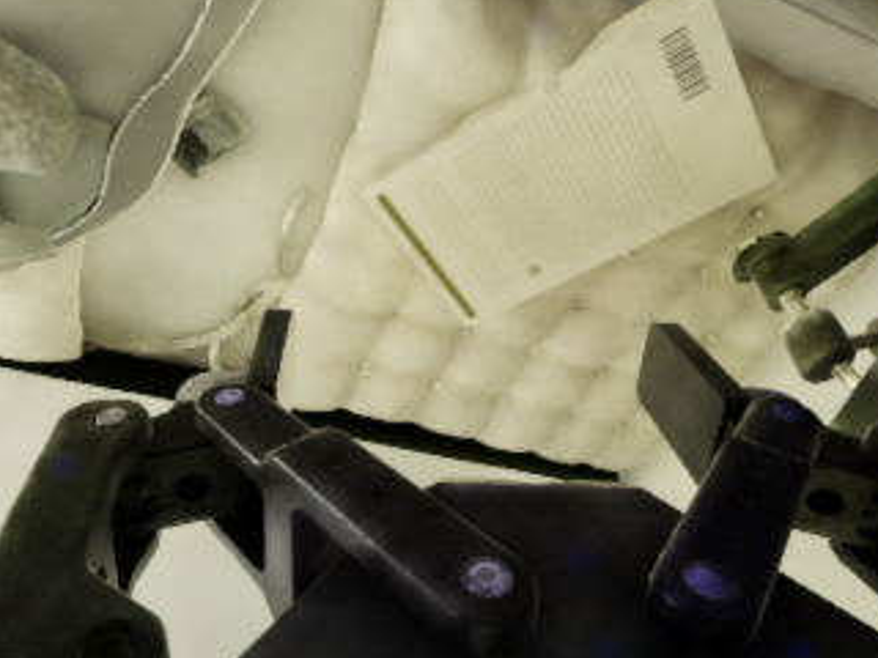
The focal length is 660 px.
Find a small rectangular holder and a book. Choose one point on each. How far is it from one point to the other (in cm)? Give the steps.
Small rectangular holder: pixel (207, 132), depth ≈ 46.6 cm
Book: pixel (522, 226), depth ≈ 43.8 cm
Gap across the image ≈ 22.8 cm
Depth gap = 46.6 − 43.8 = 2.8 cm
Straight-line distance = √(gap across the image² + depth gap²) = √(22.8² + 2.8²) = 23.0 cm
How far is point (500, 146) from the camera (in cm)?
40.5
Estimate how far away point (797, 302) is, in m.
0.382
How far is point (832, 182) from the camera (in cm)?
44.2
